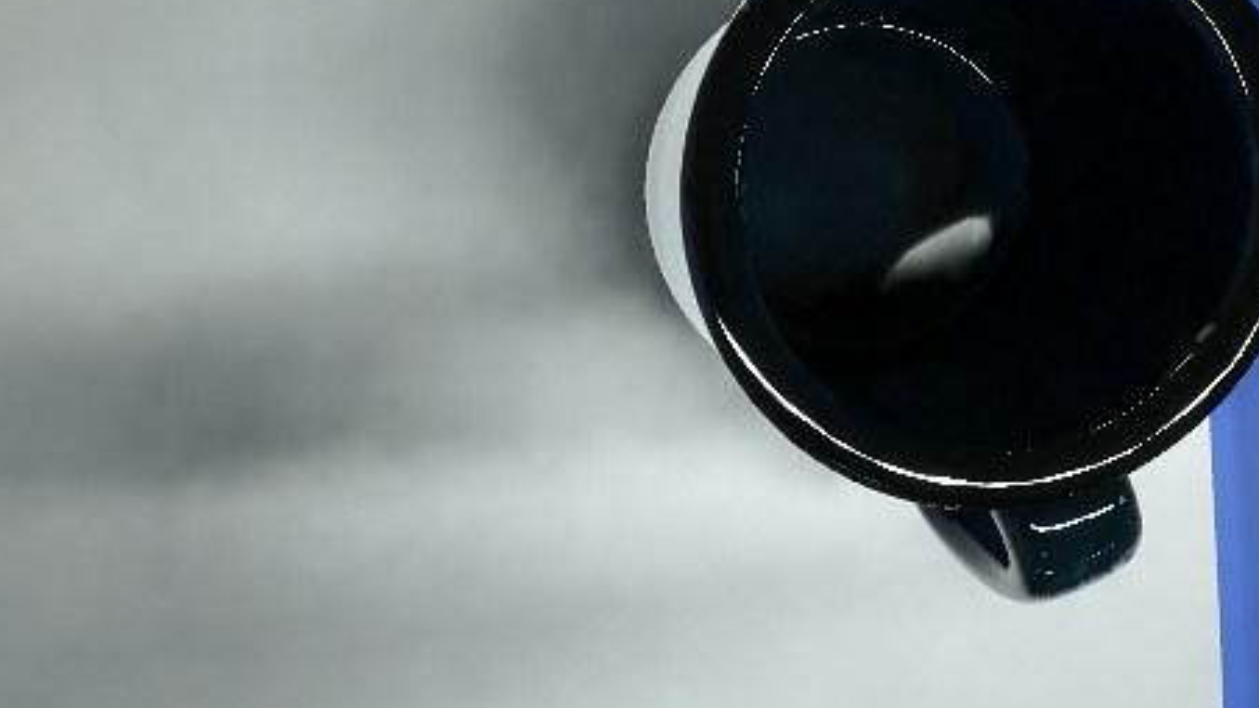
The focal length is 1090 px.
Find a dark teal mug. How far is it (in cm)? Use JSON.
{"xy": [976, 266], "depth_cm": 25.4}
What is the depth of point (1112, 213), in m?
0.217
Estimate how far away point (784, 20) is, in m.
0.170
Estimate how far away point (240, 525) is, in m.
0.260
